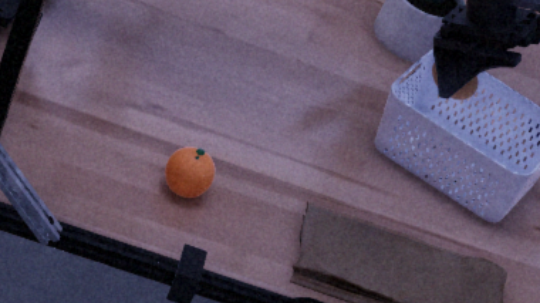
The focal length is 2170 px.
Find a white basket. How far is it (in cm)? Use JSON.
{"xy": [400, 105], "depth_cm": 245.6}
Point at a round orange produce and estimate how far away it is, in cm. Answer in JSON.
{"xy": [195, 167], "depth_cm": 228.9}
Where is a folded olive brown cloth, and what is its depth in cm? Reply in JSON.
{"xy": [452, 289], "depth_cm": 236.4}
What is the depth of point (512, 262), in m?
2.46
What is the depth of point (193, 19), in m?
2.56
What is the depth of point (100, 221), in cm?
223.7
